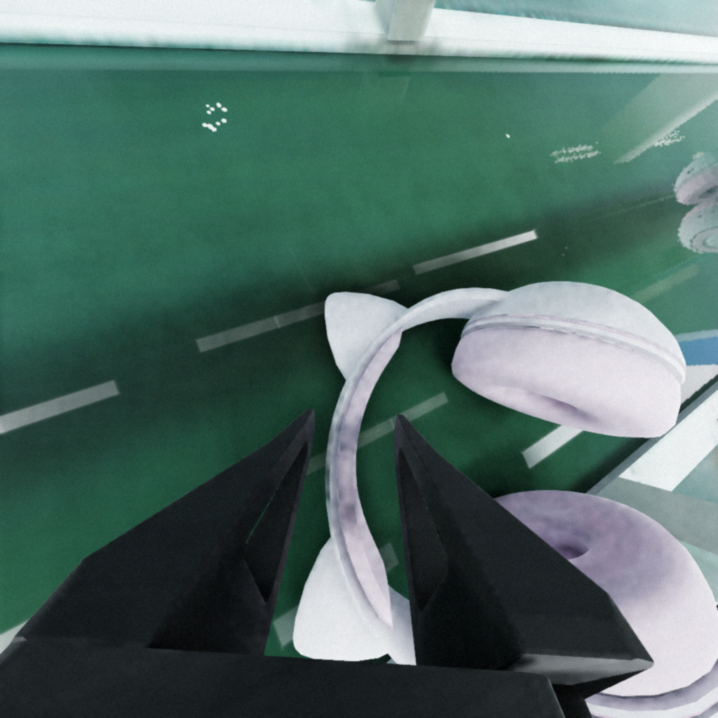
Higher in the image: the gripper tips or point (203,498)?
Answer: the gripper tips
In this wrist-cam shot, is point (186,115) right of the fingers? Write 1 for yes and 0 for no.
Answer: 0
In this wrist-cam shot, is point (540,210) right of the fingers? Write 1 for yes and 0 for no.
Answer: 1
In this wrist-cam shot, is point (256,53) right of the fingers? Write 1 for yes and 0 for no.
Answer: 0
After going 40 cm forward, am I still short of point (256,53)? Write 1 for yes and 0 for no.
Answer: 0
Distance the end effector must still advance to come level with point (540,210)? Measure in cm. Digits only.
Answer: 17.8
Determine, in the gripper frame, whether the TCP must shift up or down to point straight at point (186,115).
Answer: up
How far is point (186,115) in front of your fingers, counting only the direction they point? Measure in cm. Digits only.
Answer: 11.7
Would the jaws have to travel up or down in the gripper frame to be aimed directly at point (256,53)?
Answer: up
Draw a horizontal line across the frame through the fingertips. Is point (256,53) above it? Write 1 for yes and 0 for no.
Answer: 1
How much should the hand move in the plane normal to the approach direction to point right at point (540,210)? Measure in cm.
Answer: 17.3 to the right, 10.5 up
